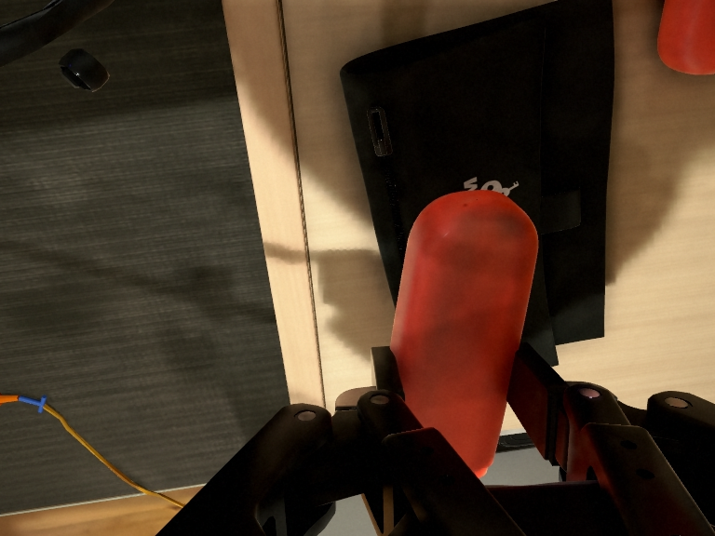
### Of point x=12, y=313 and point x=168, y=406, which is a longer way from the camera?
point x=168, y=406

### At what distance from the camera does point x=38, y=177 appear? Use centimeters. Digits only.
86.5

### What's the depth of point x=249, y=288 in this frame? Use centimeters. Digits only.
103.7

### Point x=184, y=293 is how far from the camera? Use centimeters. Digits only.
102.6

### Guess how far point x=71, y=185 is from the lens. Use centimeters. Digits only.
87.9

